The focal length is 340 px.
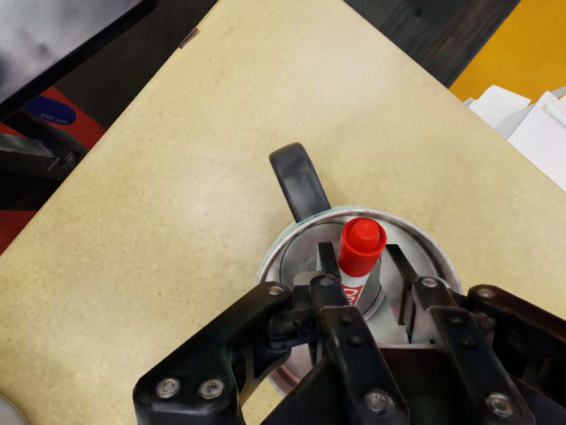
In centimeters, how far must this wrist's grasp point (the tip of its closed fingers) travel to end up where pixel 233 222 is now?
11.0

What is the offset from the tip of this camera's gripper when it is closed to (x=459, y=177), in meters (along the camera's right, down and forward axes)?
(0.093, -0.050, 0.074)

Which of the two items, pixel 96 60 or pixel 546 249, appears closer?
pixel 546 249

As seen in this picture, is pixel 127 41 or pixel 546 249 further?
pixel 127 41

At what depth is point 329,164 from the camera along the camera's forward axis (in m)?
0.248

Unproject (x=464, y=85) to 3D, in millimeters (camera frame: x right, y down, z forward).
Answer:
(524, -366, 955)

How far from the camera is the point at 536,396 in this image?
0.078 m

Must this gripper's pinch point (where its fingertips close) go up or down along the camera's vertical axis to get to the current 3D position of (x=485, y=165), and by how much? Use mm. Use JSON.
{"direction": "up", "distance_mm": 58}

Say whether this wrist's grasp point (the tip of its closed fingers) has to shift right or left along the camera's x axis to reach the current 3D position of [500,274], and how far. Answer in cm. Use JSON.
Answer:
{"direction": "right", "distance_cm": 12.4}

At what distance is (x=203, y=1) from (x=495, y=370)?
3.745 ft

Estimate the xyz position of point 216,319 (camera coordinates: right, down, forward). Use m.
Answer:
(-0.019, 0.032, 0.103)

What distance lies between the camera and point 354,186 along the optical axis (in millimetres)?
248

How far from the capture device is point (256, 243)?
0.250 metres

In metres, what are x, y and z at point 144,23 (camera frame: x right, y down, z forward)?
(-0.385, -0.531, 0.995)

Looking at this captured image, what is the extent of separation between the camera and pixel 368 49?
0.247m

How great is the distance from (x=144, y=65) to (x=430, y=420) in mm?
1111

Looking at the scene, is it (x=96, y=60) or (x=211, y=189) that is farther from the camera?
(x=96, y=60)

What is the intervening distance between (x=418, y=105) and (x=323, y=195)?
0.469ft

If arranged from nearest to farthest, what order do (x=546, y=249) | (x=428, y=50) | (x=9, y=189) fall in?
(x=546, y=249), (x=9, y=189), (x=428, y=50)

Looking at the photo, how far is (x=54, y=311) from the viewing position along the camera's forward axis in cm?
25.7

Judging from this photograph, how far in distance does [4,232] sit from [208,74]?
3.456ft

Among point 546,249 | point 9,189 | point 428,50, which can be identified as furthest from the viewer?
point 428,50

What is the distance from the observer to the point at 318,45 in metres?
0.249

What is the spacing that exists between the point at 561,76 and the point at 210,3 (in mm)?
1028

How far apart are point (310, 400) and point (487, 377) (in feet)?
0.132

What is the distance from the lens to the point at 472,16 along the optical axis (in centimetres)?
95.5

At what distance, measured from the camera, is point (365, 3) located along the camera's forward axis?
0.968 meters
